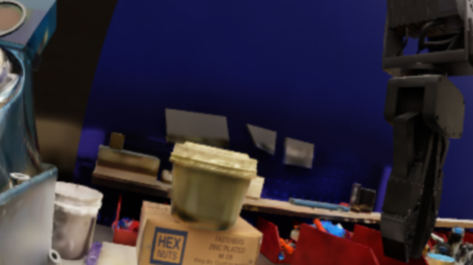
[request] Does the lidded tub @ (211,206) have a width larger than 51 mm? Answer yes or no.
[reply] Yes.
